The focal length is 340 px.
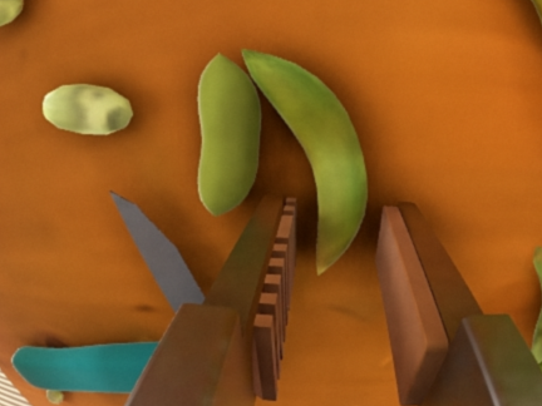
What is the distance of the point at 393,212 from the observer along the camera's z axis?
0.208 feet

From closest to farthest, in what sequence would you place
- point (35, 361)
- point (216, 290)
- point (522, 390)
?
point (522, 390), point (216, 290), point (35, 361)

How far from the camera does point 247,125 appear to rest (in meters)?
0.059

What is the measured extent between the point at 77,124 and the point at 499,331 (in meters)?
0.080

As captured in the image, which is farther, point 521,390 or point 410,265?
point 410,265

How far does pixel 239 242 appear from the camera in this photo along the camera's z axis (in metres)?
0.054

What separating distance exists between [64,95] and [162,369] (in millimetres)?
62

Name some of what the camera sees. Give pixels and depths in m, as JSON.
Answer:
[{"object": "green edamame pod", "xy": [314, 107], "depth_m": 0.055}, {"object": "small knife", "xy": [54, 367], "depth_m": 0.100}]

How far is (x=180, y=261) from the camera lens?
0.076 metres

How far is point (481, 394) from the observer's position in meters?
0.023

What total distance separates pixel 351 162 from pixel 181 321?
0.041 m

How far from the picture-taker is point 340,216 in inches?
2.47

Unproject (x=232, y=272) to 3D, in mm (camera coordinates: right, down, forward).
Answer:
(-5, 10, 47)

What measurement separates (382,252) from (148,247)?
2.05 inches

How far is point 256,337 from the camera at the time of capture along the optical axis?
3.7 cm

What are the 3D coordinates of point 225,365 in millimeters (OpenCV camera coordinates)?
(-4, 15, 28)

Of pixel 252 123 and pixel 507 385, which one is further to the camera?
pixel 252 123

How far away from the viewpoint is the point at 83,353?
0.098 metres
